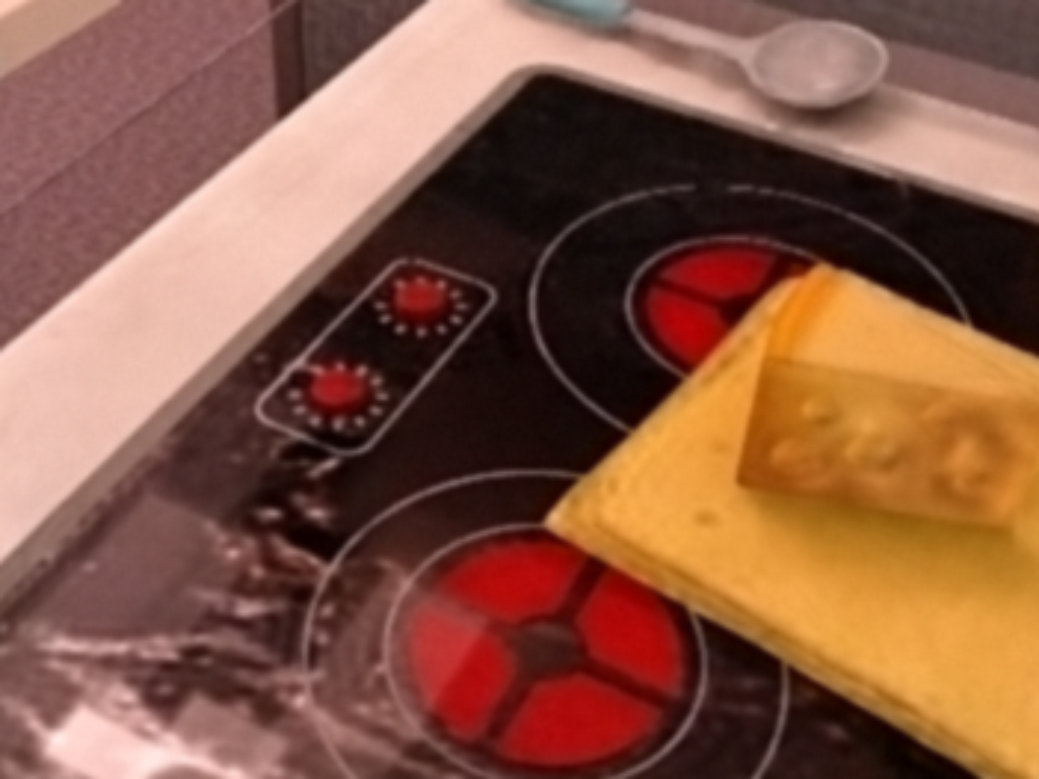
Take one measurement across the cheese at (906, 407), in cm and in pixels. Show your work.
Actual size ≈ 4.0 cm
Edges: (883, 509), (926, 320)
Size in pixels = √((926 - 883)² + (509 - 320)²) = 194 px
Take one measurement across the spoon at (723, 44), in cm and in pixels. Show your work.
Actual size ≈ 11.3 cm
Edges: (538, 7), (881, 77)
Size in pixels = √((881 - 538)² + (77 - 7)²) = 350 px
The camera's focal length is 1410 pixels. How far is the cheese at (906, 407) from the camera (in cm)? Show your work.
Depth = focal length · actual size / size in pixels = 1410 · 4.0 / 194 = 29.1 cm
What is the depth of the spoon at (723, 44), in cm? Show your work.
Depth = focal length · actual size / size in pixels = 1410 · 11.3 / 350 = 45.5 cm
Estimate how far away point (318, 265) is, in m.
0.35
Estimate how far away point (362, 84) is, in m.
0.42
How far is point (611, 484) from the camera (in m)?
0.29
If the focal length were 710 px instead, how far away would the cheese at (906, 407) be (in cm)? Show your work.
Depth = focal length · actual size / size in pixels = 710 · 4.0 / 194 = 14.6 cm
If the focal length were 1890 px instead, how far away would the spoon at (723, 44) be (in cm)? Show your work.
Depth = focal length · actual size / size in pixels = 1890 · 11.3 / 350 = 61.0 cm
